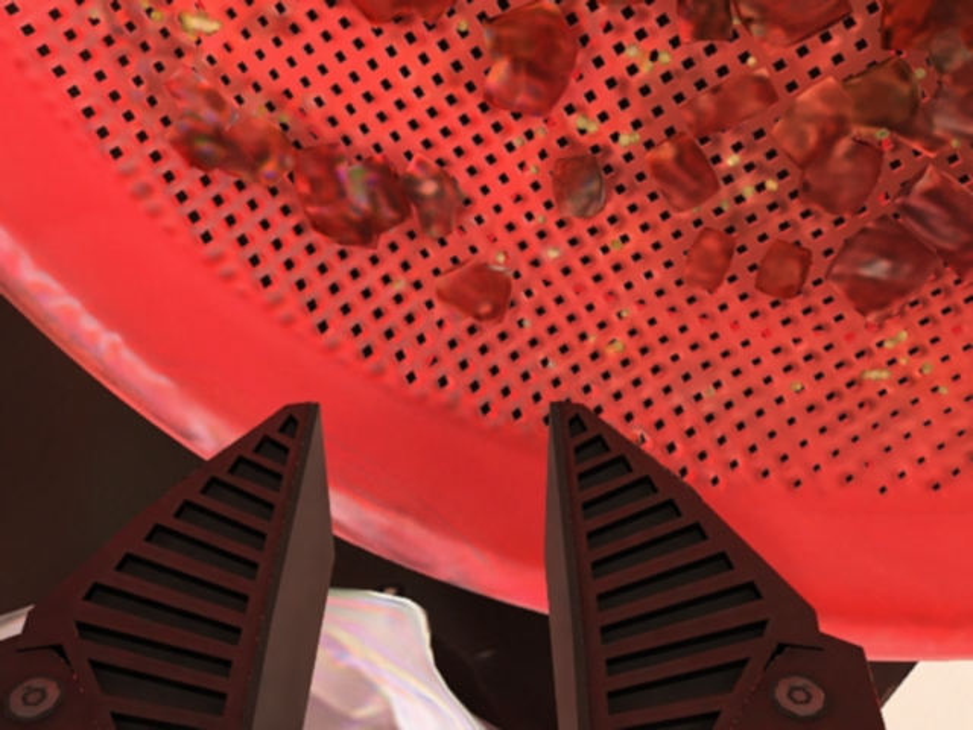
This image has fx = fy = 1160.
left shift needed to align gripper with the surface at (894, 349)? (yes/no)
no

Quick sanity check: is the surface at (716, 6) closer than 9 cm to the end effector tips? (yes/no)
no

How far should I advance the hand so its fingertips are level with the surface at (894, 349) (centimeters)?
13 cm

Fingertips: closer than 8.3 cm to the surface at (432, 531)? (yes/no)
no

